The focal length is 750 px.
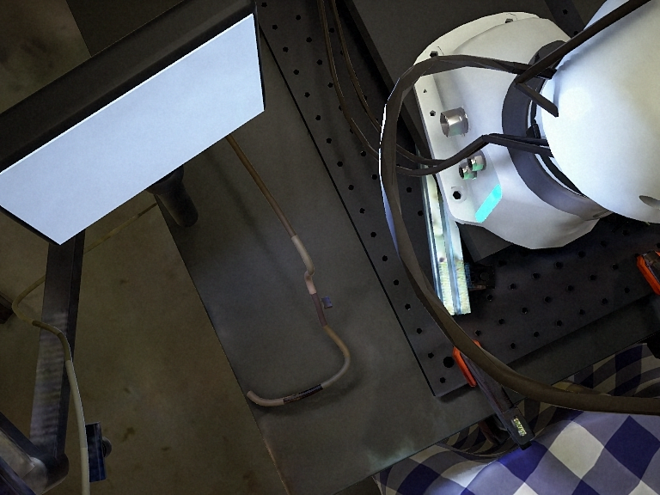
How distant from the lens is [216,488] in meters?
1.427

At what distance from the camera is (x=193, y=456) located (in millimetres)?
1432

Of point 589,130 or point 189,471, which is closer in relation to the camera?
point 589,130

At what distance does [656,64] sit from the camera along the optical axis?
0.309 m

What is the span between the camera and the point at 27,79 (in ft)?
4.963

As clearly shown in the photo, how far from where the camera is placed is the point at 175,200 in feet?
1.919

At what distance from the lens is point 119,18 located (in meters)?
0.745

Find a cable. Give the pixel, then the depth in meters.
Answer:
[335,378], 0.682 meters

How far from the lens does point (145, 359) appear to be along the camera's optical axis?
1.451 metres

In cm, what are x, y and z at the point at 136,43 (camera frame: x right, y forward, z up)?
(-9.3, 36.0, 9.8)

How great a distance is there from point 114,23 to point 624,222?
21.17 inches

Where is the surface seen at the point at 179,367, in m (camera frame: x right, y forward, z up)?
(-0.293, 1.454, -0.233)

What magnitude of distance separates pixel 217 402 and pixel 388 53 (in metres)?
0.932

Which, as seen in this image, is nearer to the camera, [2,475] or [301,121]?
[2,475]

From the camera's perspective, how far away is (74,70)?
1.170 ft

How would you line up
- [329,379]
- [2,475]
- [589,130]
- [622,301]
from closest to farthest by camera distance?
[589,130] < [2,475] < [329,379] < [622,301]

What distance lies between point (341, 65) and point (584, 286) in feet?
1.054

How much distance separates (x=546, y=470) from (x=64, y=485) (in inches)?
39.33
